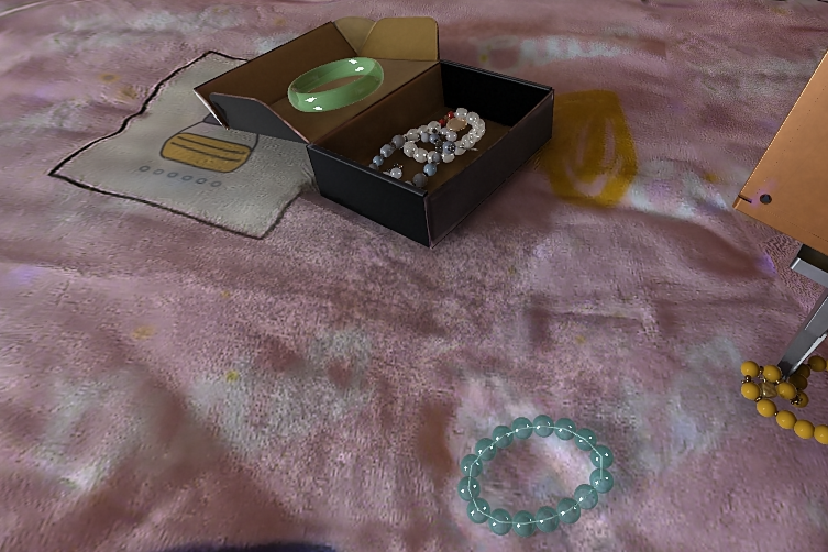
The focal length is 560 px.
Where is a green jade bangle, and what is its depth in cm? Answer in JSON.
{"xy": [334, 102], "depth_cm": 40.8}
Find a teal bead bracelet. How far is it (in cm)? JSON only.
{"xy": [541, 518], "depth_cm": 25.7}
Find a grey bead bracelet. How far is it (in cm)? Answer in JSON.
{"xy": [451, 148], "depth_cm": 39.3}
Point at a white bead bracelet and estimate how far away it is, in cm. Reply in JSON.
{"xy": [468, 141], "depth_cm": 41.2}
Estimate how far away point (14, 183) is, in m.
0.394
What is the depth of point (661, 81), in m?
0.483
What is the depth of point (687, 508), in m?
0.260
